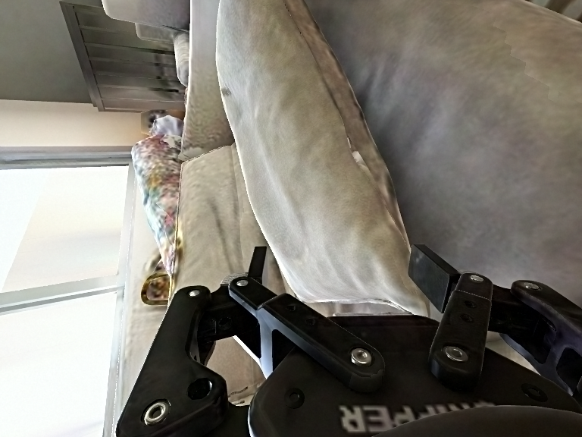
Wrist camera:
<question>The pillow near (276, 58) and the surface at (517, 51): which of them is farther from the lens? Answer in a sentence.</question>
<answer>Of the pillow near (276, 58) and the surface at (517, 51), the more distant from the viewpoint is the pillow near (276, 58).</answer>
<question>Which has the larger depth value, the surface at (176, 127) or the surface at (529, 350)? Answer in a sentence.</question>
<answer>Out of the surface at (176, 127) and the surface at (529, 350), the one further from the camera is the surface at (176, 127).</answer>
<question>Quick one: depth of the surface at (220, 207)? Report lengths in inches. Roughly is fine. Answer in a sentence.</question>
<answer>In camera coordinates, the surface at (220, 207) has a depth of 32 in.</answer>
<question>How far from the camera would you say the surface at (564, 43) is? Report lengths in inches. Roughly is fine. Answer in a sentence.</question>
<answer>Looking through the camera, the surface at (564, 43) is about 8 in away.</answer>
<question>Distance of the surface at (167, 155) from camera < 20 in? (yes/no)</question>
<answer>no</answer>
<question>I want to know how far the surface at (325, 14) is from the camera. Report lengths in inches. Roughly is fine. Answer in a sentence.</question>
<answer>The camera sees the surface at (325, 14) at a depth of 16 in.</answer>
